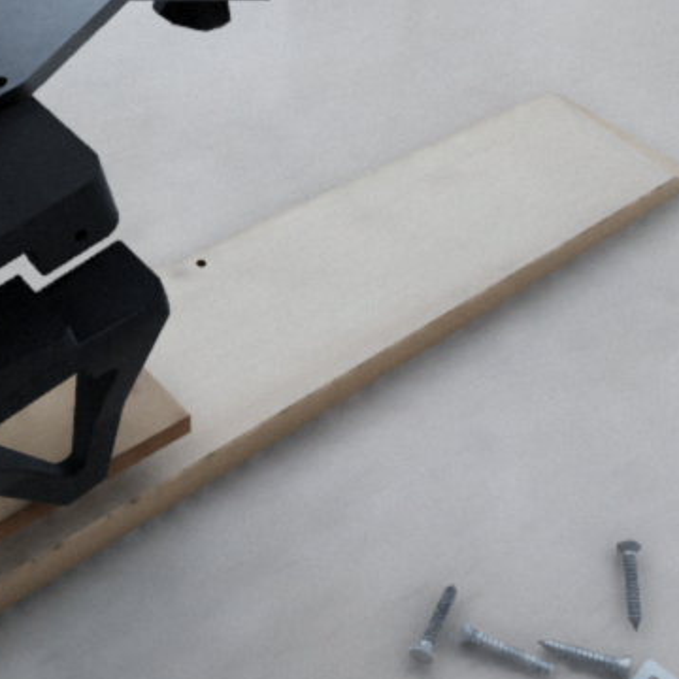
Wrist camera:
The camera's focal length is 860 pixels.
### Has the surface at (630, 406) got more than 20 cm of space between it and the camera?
yep

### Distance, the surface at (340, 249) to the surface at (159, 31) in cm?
21.4 cm

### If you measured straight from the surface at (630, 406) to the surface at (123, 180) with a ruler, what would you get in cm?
23.2 cm

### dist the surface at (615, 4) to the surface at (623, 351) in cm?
31.1 cm

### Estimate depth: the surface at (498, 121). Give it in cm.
42.1 cm

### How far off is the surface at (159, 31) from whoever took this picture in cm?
48.0 cm

